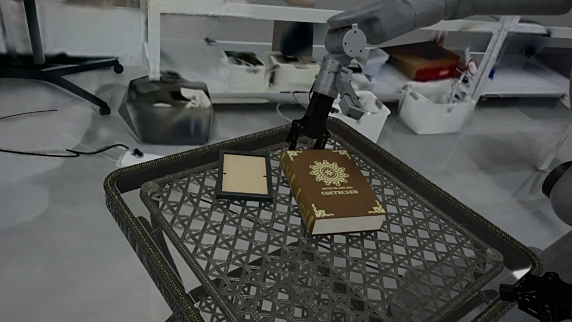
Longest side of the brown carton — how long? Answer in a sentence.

Based on the photo, the length of the brown carton is estimated at 2.0 ft.

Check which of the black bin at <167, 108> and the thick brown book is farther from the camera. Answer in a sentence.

Ranking the black bin at <167, 108> and the thick brown book by depth, the farther comes out as the black bin.

